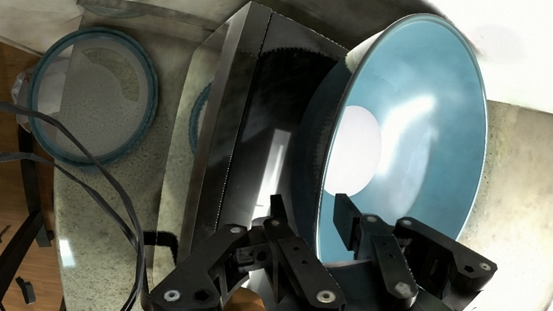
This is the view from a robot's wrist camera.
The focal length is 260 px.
Distance from the fingertips to point (x=192, y=98): two hundred twenty-nine millimetres.
Laterally, point (x=184, y=207) lies away from the gripper tips by one hundred ten millimetres left.
The gripper-frame vertical offset from the gripper line to point (x=289, y=34) comes out to one hundred thirty-six millimetres up.
In the pointing direction, the distance still to close between the jaws and point (x=184, y=207) is ninety-one millimetres.
The approach depth from the fingertips to point (x=289, y=34) is about one hundred twenty millimetres.
